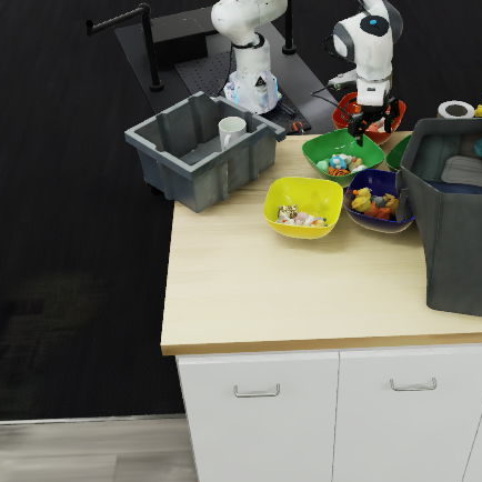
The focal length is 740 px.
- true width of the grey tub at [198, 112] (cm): 38
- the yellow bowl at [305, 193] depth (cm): 200
